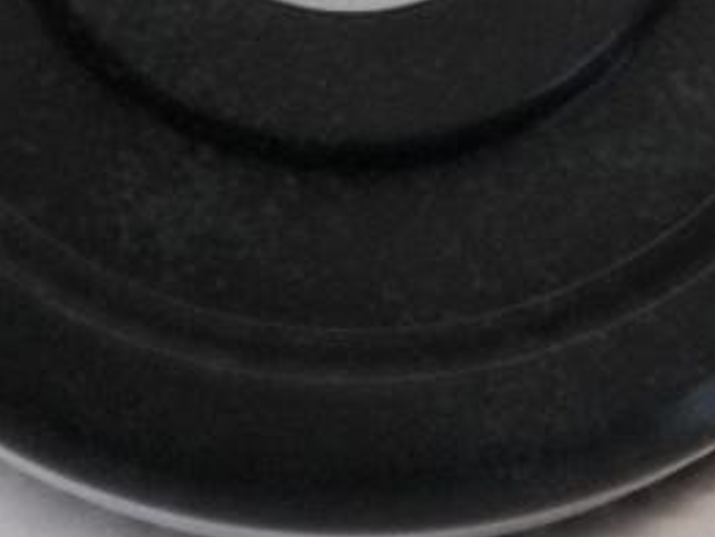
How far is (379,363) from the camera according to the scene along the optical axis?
0.420ft

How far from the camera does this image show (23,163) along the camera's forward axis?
0.434 feet

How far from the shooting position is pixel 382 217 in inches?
5.20

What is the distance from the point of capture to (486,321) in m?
0.131

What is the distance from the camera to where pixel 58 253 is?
13.1 centimetres

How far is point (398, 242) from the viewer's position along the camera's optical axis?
132 mm

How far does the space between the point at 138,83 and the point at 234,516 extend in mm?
28

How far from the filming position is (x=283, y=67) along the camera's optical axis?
0.132m

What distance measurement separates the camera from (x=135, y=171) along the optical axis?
132mm

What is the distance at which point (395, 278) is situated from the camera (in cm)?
13.1

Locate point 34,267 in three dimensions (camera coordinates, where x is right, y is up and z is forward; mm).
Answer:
(-20, 0, 129)

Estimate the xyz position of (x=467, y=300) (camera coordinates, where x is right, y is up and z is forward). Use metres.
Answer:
(0.007, -0.002, 0.131)

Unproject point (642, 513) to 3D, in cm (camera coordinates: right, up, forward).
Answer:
(1.9, -1.6, 13.5)
